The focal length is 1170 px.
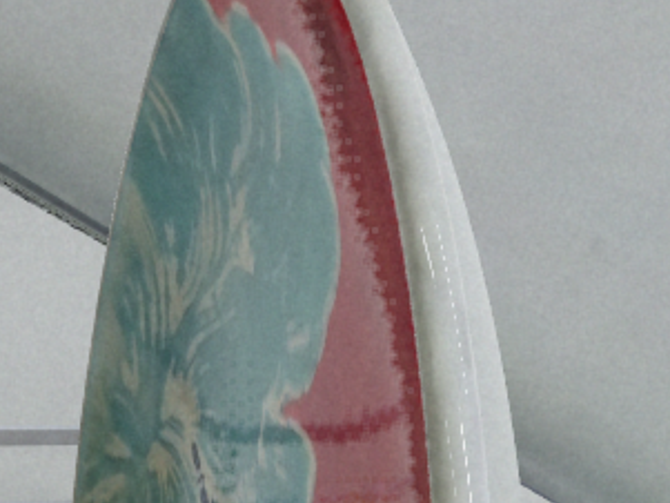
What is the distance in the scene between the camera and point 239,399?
22.5cm

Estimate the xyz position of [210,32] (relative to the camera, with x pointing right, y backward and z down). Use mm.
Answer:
(-22, -213, -39)

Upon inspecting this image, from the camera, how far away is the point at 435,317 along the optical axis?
0.09 meters

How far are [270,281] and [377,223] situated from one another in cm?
6.2

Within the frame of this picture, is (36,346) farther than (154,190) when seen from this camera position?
Yes

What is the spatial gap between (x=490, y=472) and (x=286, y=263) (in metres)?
0.11

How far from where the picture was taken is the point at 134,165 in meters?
0.26

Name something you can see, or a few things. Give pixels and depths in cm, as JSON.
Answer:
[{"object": "plate", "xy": [363, 350], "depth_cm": 16.0}]

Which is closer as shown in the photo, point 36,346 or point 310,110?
point 310,110

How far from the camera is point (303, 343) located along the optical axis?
189 mm

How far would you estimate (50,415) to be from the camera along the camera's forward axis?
56.0cm

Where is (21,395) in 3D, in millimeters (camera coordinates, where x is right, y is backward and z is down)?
(-142, -561, 65)

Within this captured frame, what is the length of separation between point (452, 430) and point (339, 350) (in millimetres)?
81

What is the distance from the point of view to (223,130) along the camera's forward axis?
22.3cm

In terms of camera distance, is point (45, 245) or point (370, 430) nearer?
point (370, 430)

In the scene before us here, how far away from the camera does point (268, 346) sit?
20.9 centimetres

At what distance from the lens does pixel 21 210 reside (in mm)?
630
